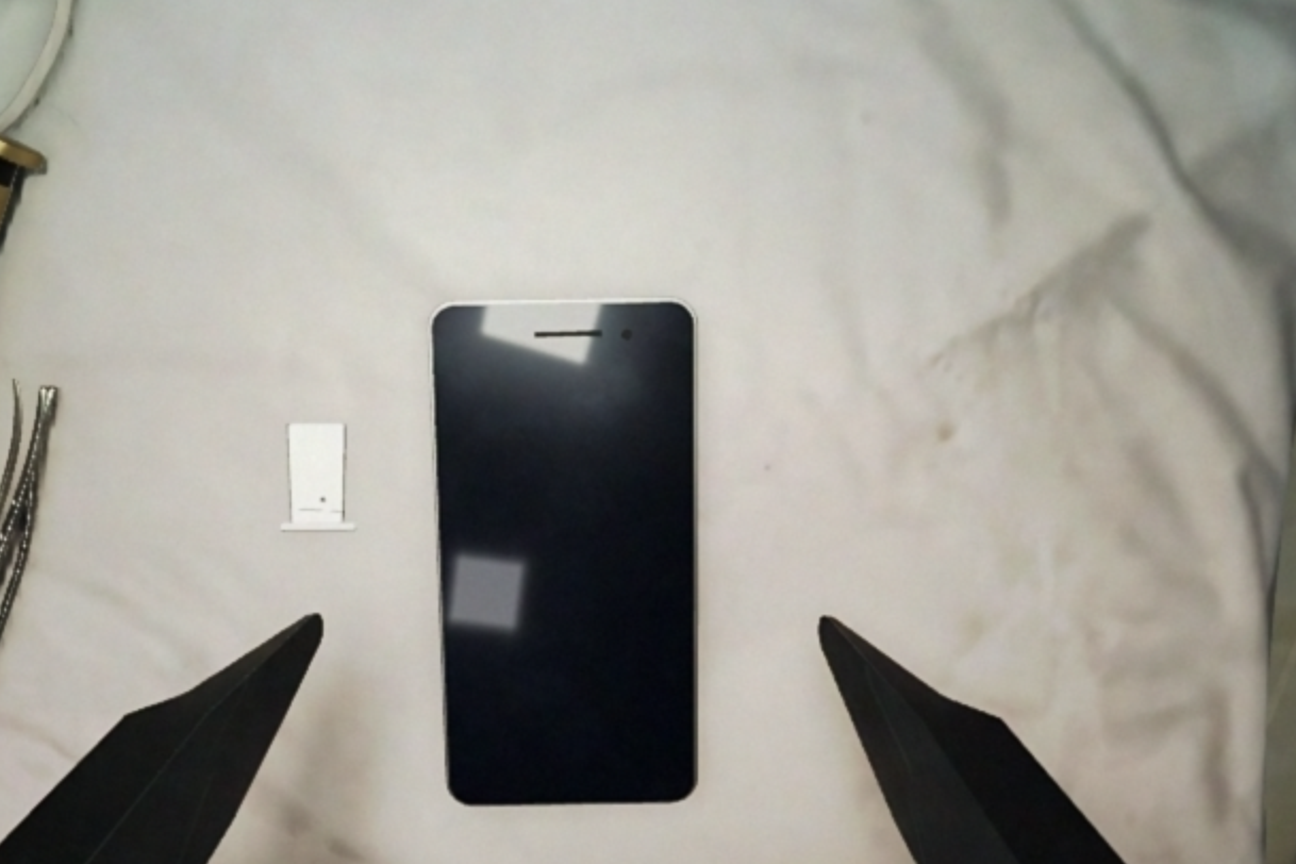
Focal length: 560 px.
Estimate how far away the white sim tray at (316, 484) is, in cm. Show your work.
True size ≈ 3.2 cm
Edge pixels: (319, 424), (319, 531)
Size in the image = 531 - 424 = 107 px
Depth = focal length × true size / size in the image = 560 × 3.2 / 107 = 16.7 cm
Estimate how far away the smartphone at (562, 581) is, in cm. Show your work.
True size ≈ 15.2 cm
Edge pixels: (562, 298), (562, 806)
Size in the image = 806 - 298 = 508 px
Depth = focal length × true size / size in the image = 560 × 15.2 / 508 = 16.8 cm
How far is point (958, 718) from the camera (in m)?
0.08
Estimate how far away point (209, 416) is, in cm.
16.9
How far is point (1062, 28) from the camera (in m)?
0.16
